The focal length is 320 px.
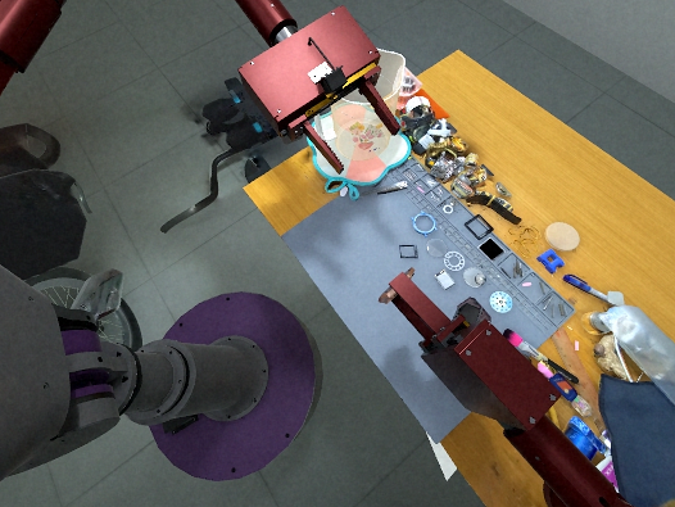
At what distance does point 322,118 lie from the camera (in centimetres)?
68.4

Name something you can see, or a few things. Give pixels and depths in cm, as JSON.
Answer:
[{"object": "beige disc", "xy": [566, 234], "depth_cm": 56.8}, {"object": "grey work mat", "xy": [344, 227], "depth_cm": 60.1}, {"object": "watch strap", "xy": [506, 208], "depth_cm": 58.2}]

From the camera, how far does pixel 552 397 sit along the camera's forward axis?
27.4 cm

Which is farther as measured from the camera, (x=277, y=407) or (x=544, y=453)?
(x=277, y=407)

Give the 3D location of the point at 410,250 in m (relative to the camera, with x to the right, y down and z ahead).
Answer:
(0.134, -0.007, 0.579)

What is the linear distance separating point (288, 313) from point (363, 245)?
0.61m

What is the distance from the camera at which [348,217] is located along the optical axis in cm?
60.8

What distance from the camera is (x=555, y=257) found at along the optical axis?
0.55 metres

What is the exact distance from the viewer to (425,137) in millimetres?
626

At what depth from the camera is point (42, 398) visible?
0.30m

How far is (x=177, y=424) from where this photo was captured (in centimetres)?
97.7

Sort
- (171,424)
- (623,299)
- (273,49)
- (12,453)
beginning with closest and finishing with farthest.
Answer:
(12,453) → (273,49) → (623,299) → (171,424)

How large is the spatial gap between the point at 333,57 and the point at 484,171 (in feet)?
1.21

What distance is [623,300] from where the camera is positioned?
51.1 centimetres

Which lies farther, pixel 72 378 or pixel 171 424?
pixel 171 424

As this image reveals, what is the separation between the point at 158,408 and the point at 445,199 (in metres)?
0.68

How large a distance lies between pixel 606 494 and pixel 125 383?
0.60 meters

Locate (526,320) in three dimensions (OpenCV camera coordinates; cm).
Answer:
(31.3, 10.8, 52.9)
